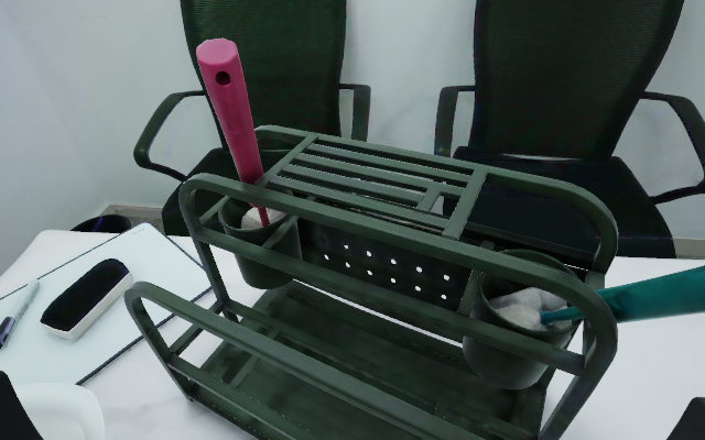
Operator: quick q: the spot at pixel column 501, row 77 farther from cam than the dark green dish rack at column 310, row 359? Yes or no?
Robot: Yes.
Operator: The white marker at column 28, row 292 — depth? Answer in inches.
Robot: 21.9
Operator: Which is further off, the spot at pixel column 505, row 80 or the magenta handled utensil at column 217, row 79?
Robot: spot at pixel column 505, row 80
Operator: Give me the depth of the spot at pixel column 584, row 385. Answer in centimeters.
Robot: 24.4
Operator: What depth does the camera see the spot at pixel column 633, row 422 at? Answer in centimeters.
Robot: 39.9
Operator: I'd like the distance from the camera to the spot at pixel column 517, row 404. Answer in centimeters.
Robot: 40.4
